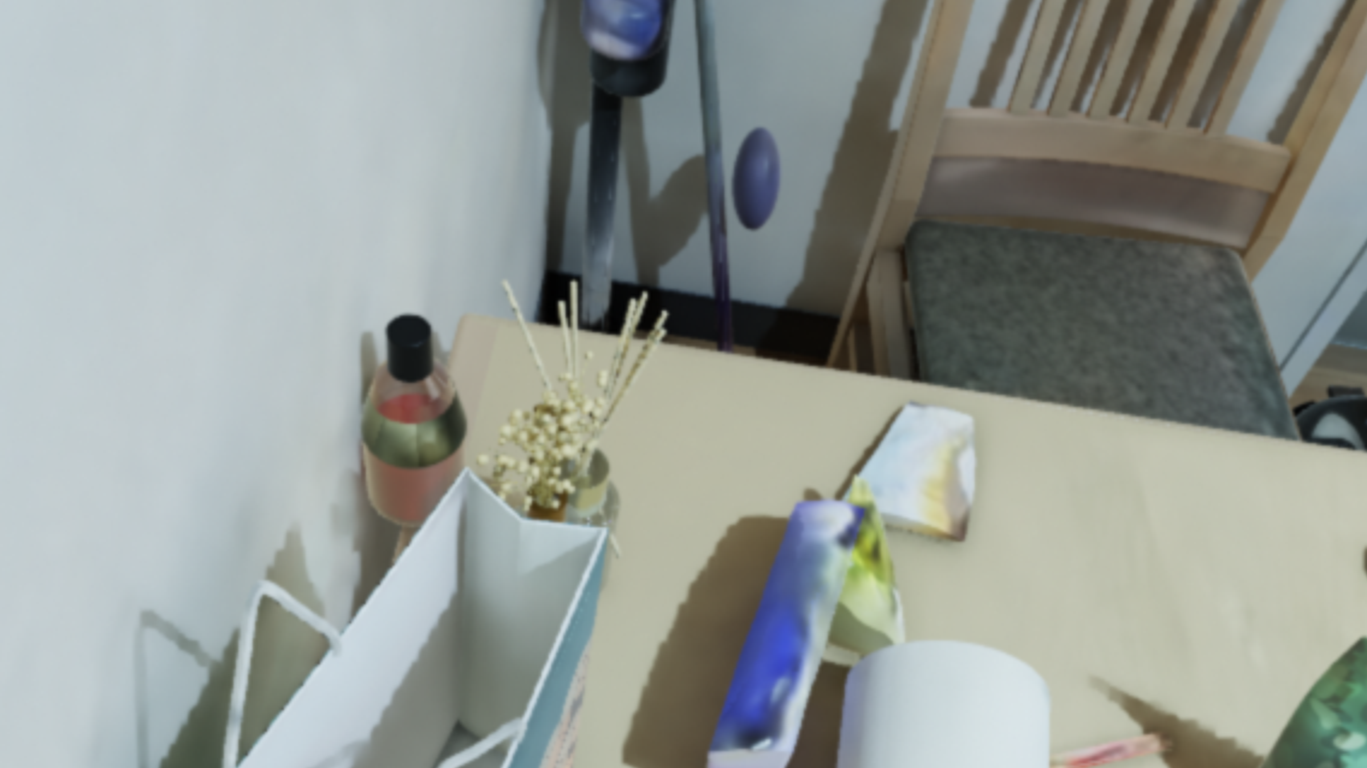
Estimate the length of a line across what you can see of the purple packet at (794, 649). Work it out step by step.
Real span ≈ 4.0 cm
Opposite edges: (749, 635), (820, 658)
Span in the image = √((820 − 749)² + (658 − 635)²) = 75 px
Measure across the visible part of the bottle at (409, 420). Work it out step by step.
Real span ≈ 5.6 cm
Opposite edges: (361, 420), (466, 420)
Span in the image = 466 − 361 = 105 px
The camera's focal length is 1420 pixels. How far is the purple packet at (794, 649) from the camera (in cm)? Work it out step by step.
Distance = focal length × real span ÷ span in the image = 1420 × 4.0 ÷ 75 = 75.7 cm
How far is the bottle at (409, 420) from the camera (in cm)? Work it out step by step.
Distance = focal length × real span ÷ span in the image = 1420 × 5.6 ÷ 105 = 75.7 cm
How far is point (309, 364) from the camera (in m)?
0.661
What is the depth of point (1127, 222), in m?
1.654
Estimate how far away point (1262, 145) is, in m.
1.582
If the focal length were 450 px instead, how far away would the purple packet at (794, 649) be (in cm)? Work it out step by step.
Distance = focal length × real span ÷ span in the image = 450 × 4.0 ÷ 75 = 24.0 cm
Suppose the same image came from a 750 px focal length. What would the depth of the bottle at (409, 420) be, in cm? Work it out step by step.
Distance = focal length × real span ÷ span in the image = 750 × 5.6 ÷ 105 = 40.0 cm
